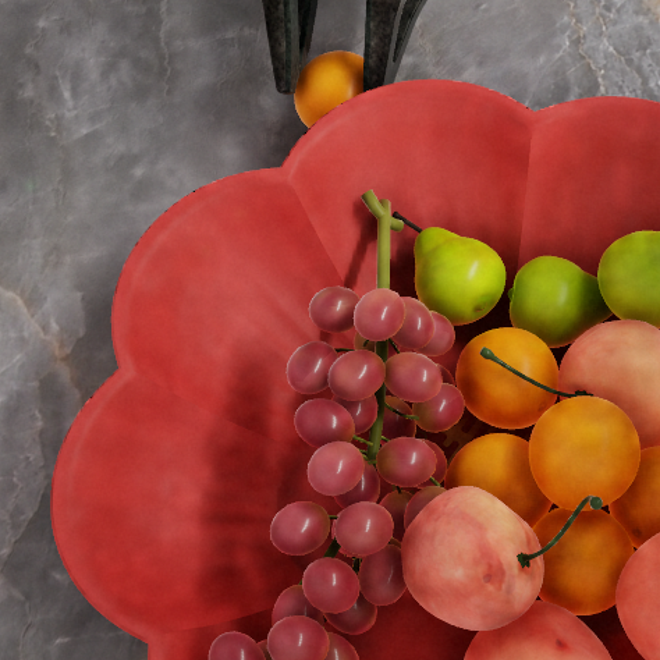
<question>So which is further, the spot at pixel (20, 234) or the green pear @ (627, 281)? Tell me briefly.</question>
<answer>The spot at pixel (20, 234) is the farther one.</answer>
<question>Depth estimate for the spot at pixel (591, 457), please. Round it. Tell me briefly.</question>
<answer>37cm, roughly.</answer>
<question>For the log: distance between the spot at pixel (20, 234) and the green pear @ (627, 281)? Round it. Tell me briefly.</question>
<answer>Around 23cm, point to point.</answer>
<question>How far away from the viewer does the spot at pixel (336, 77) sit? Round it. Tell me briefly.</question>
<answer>Approximately 45cm.</answer>
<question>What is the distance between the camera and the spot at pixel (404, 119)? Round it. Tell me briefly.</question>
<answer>Close to 44cm.</answer>
